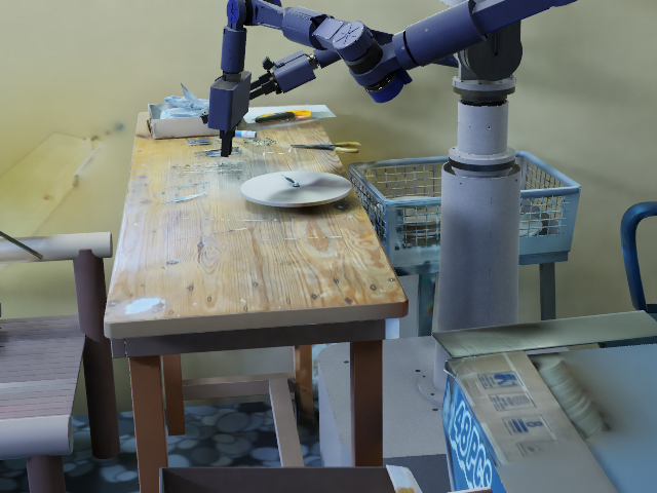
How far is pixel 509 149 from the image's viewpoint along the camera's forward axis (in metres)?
2.307

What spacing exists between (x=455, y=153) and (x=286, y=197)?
0.448 metres

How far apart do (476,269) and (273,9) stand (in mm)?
663

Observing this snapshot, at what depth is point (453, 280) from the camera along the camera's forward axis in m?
2.332

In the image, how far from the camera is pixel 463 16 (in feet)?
6.058

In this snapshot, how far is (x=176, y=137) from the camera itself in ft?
8.245

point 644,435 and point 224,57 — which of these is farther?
point 224,57

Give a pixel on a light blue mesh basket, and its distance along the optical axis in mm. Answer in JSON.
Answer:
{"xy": [395, 232], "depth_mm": 2586}

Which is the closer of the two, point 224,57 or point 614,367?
point 614,367

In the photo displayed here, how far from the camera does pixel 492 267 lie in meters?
2.297

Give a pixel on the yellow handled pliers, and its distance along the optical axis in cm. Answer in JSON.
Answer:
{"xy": [339, 149], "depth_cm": 237.9}

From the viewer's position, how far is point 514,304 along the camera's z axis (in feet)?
7.754

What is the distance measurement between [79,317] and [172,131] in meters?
0.547

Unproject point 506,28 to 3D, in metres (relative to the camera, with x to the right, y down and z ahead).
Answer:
(0.338, -0.414, 2.141)

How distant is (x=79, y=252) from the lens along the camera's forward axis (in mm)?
2659

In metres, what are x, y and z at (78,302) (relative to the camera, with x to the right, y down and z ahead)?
(-0.602, 0.135, 2.716)

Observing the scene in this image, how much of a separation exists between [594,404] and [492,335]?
26.2 centimetres

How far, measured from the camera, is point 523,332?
1813 millimetres

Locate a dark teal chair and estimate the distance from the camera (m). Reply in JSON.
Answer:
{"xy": [632, 218], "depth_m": 2.451}

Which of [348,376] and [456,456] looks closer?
[456,456]
